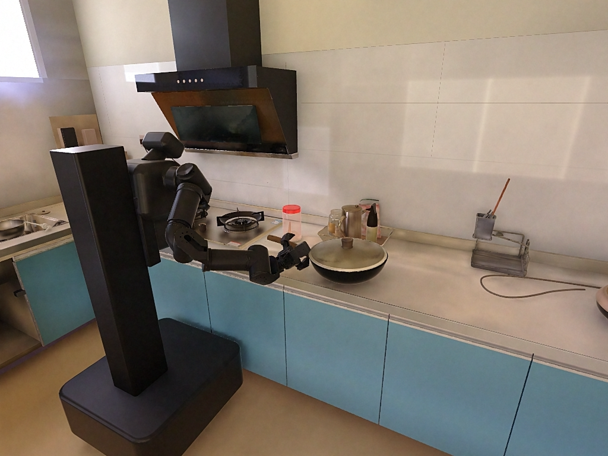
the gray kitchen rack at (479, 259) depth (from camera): 1.59 m
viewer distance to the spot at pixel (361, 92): 1.71 m
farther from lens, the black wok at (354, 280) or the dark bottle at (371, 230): the dark bottle
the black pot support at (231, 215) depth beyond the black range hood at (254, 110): 0.35 m
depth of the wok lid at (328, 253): 1.40 m
